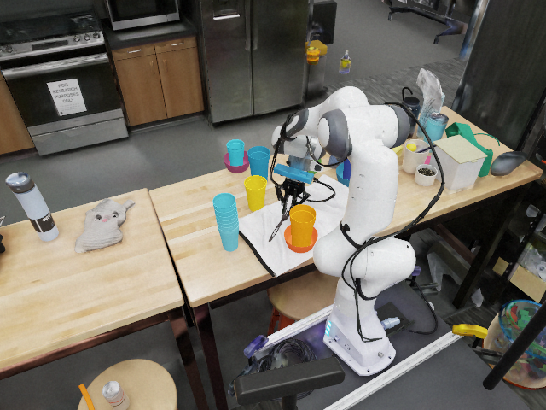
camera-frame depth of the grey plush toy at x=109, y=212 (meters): 1.6
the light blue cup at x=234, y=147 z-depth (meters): 1.8
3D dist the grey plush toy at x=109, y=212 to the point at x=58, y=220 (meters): 0.2
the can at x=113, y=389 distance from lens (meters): 1.3
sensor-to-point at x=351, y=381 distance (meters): 1.2
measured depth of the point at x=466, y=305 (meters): 2.5
